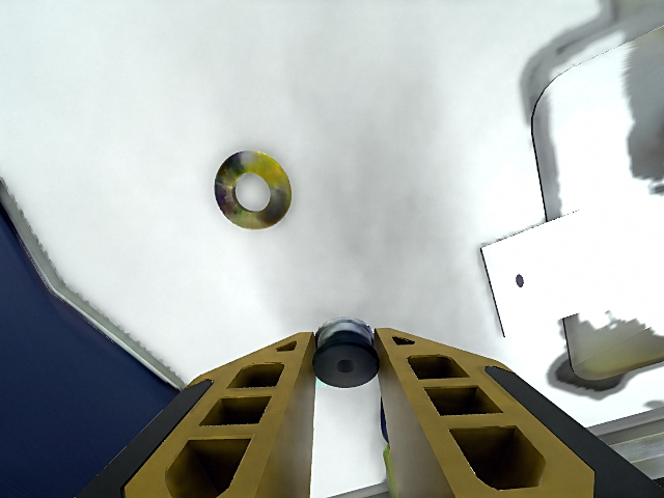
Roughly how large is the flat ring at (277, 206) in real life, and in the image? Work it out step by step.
Physical size: about 3.6 cm
Edges: (234, 154), (270, 226)
Size in pixels = sqrt((270 - 234)^2 + (226 - 154)^2) = 80 px
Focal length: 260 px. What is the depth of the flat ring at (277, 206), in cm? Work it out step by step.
Depth = focal length * physical size / size in pixels = 260 * 3.6 / 80 = 11.7 cm
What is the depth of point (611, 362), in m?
0.158
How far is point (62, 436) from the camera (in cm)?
17.3
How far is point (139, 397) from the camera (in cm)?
16.2
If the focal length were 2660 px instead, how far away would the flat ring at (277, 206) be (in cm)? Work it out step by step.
Depth = focal length * physical size / size in pixels = 2660 * 3.6 / 80 = 119.7 cm
